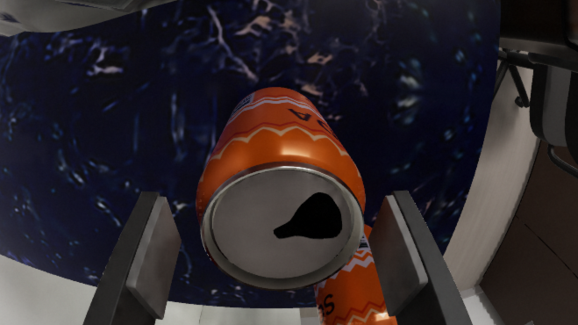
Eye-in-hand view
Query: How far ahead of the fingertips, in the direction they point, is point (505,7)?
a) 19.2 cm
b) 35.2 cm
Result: a)
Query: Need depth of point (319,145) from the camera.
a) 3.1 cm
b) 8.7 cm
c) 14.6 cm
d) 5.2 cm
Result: b)
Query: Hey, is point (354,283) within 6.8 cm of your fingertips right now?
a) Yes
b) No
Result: b)
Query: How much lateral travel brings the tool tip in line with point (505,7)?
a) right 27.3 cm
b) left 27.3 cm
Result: a)
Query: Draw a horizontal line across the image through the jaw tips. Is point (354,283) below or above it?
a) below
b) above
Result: a)
